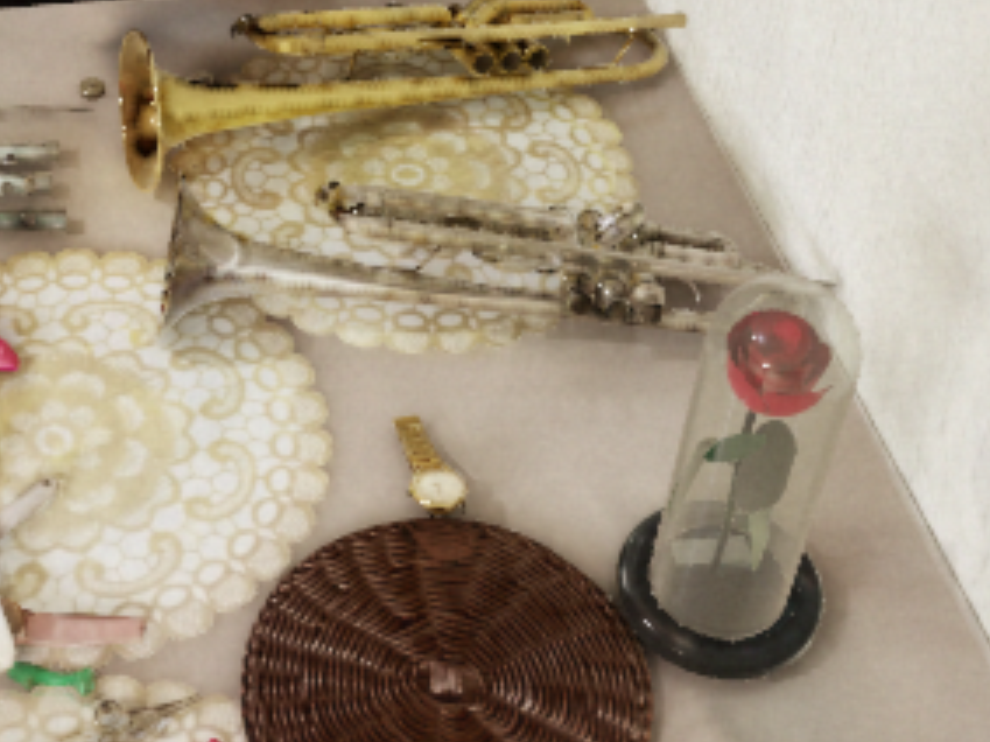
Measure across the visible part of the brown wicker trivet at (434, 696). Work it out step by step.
Actual size ≈ 25.2 cm
Endpoints: (242, 696), (654, 696)
Size in pixels = 654 - 242 = 412 px
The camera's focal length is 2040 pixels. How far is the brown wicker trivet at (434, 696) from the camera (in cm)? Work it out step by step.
Depth = focal length · actual size / size in pixels = 2040 · 25.2 / 412 = 124.8 cm
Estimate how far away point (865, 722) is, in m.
1.257
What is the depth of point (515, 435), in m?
1.406
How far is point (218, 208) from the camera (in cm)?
154.6
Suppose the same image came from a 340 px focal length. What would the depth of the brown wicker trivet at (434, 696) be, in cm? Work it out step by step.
Depth = focal length · actual size / size in pixels = 340 · 25.2 / 412 = 20.8 cm
